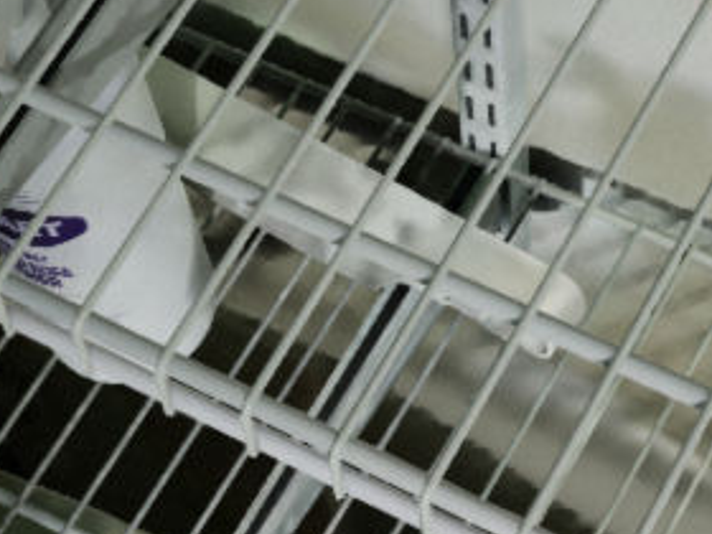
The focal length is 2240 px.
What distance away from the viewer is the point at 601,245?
1106 mm

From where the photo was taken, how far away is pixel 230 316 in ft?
4.735

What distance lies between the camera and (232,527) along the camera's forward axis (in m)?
1.835

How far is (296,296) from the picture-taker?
1359 mm

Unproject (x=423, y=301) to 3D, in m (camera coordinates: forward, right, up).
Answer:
(0.561, 0.017, -0.009)

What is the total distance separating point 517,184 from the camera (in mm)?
1073

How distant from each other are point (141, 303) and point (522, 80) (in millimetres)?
206

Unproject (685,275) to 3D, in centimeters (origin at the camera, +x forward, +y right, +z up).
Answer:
(108.8, 16.0, -0.4)

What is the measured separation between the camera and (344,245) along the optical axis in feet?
1.872

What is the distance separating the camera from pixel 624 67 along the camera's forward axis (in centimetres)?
96.2

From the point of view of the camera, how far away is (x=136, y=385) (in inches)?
22.95

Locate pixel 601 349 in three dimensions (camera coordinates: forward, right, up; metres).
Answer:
(0.552, 0.061, -0.020)

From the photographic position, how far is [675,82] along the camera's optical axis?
952 mm
